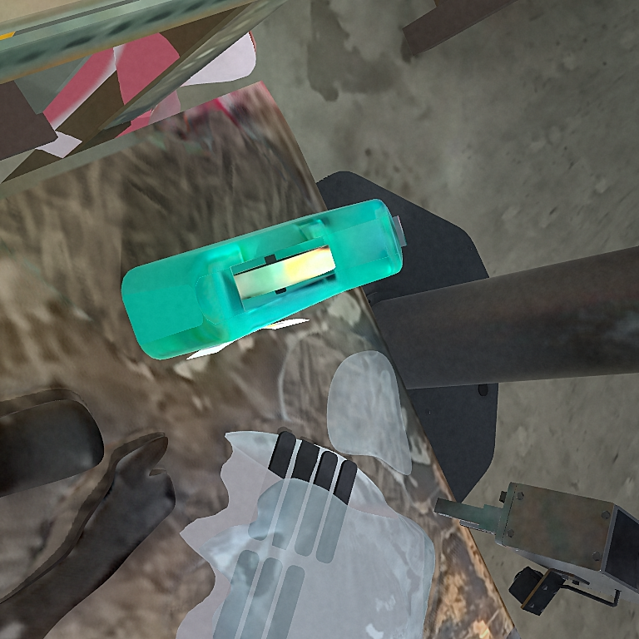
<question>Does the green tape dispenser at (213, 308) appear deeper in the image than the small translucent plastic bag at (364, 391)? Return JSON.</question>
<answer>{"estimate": false}</answer>
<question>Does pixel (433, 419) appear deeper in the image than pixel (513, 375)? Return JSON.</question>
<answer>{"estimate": true}</answer>
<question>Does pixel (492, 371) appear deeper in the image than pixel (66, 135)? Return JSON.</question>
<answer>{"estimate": true}</answer>
